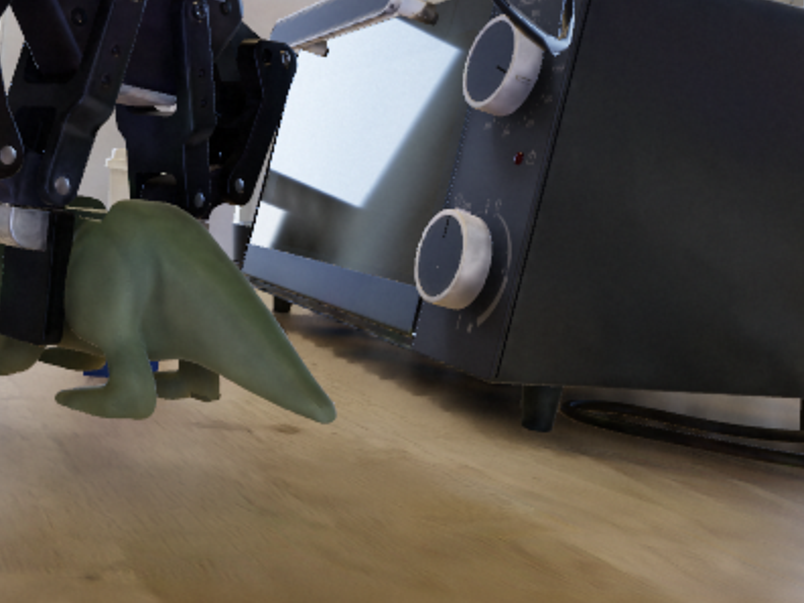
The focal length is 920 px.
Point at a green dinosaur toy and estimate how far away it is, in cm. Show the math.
Position in the image: (135, 299)
Endpoints: (127, 418), (132, 199)
Size in pixels = √((132 - 127)² + (418 - 199)²) = 219 px
True size ≈ 5.9 cm
Depth = focal length × true size / size in pixels = 920 × 5.9 / 219 = 24.8 cm
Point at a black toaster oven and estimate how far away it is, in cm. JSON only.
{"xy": [545, 173], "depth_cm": 37.7}
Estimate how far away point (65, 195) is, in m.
0.25
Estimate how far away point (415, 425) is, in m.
0.38
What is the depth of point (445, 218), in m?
0.40
